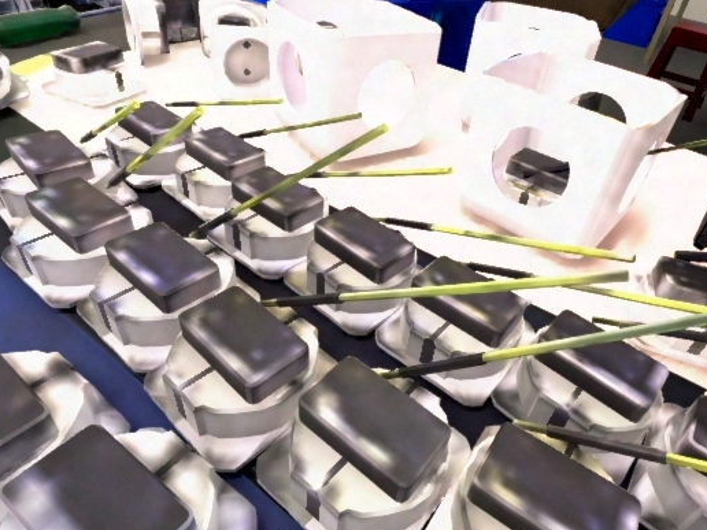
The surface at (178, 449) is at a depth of 5.1 in.
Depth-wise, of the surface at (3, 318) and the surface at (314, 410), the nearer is the surface at (314, 410).
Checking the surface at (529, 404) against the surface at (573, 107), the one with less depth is the surface at (529, 404).
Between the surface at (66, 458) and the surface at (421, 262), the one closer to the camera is the surface at (66, 458).
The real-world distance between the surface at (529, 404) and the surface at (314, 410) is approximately 2.9 in.
